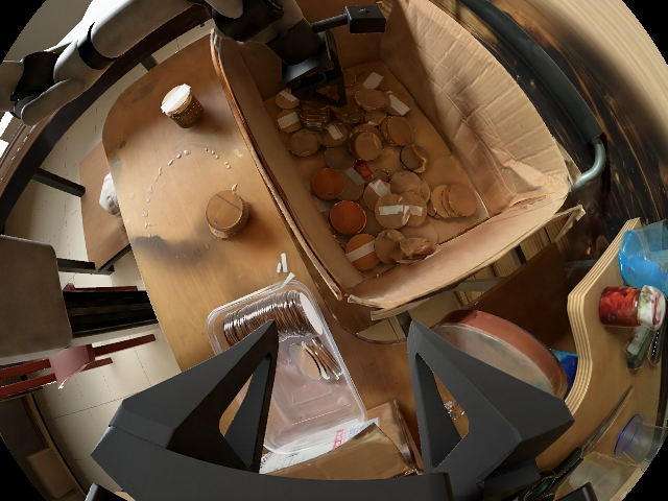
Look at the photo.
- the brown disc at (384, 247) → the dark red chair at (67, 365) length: 128.4 cm
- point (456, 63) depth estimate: 25.5 cm
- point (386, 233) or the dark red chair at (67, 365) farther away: the dark red chair at (67, 365)
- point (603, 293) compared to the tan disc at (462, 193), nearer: point (603, 293)
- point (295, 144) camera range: 37.9 cm
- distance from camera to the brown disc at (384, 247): 35.1 cm
